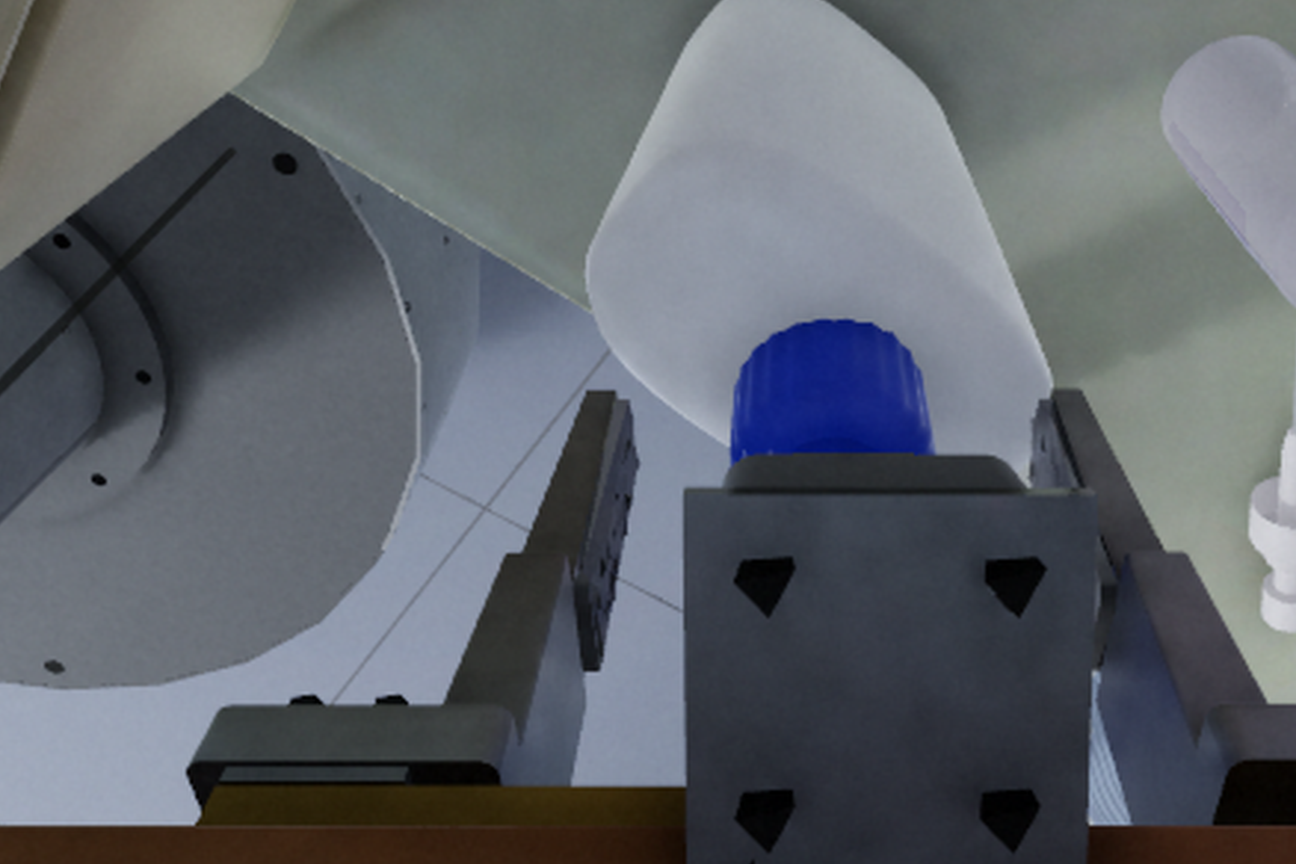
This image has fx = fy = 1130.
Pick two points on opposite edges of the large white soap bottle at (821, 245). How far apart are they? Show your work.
Real size ≈ 7.8 cm
Edges: (633, 155), (1041, 350)
Apparent size = √((1041 − 633)² + (350 − 155)²) = 452 px
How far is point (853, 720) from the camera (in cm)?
7.5
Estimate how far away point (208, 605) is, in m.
0.73
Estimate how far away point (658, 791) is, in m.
0.10
